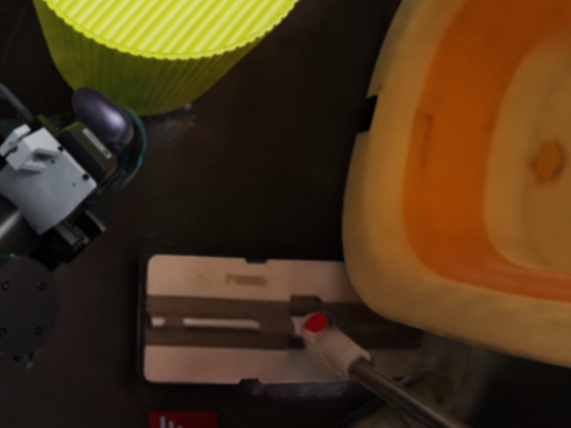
(1) From this vantage point, how far off is the yellow bucket at pixel <156, 88> (mm)? Reply in plain English.
Solution: About 536 mm.
(2) Tell me how far into the scene the flat mop at pixel <207, 336> sits, measured from the camera. Use mm. Reply in plain English.
Solution: About 659 mm from the camera.
(3) the depth at the spot at pixel <29, 275> (mm)? Reply in plain English.
Solution: Maybe 311 mm.
